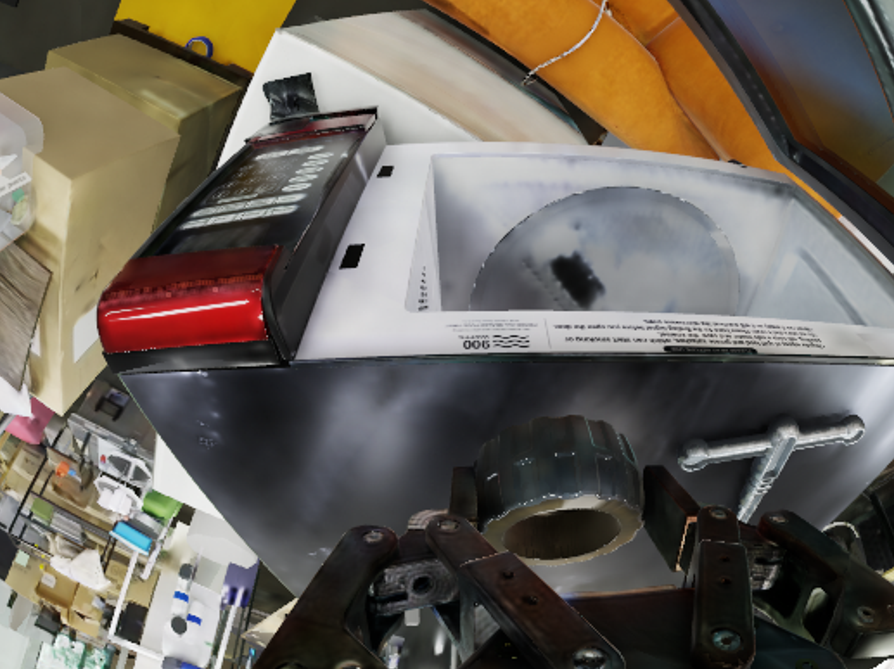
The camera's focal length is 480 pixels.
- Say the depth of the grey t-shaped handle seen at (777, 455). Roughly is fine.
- 22 cm
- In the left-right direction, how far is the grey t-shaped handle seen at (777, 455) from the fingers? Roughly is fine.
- Right 13 cm
